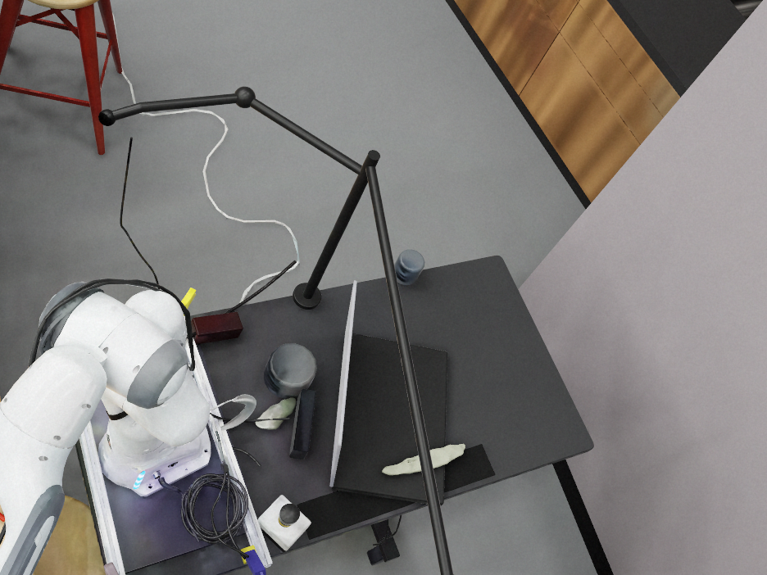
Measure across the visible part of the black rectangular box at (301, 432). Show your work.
Actual span ≈ 15.2 cm
Opposite edges: (298, 459), (307, 389)
Span in pixels = √((307 − 298)² + (459 − 389)²) = 71 px
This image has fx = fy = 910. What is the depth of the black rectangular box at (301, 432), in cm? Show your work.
Depth = focal length × actual span / span in pixels = 910 × 15.2 / 71 = 194.8 cm
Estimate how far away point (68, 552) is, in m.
1.977
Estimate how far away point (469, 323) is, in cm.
234.0
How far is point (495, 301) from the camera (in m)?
2.406
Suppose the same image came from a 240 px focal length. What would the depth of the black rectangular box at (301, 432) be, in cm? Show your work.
Depth = focal length × actual span / span in pixels = 240 × 15.2 / 71 = 51.4 cm
